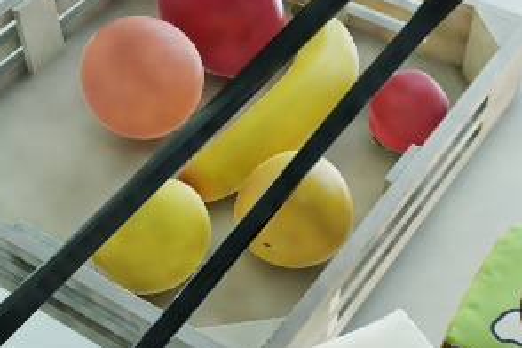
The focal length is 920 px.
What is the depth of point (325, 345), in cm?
38.1
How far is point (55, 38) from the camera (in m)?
0.601
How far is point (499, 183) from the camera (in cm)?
54.3
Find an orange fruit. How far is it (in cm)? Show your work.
Pixel: (118, 82)
Opposite edges: (80, 77), (204, 77)
Size in pixels = 204 - 80 = 124 px
Actual size ≈ 7.0 cm
Depth = focal length * actual size / size in pixels = 920 * 7.0 / 124 = 51.9 cm
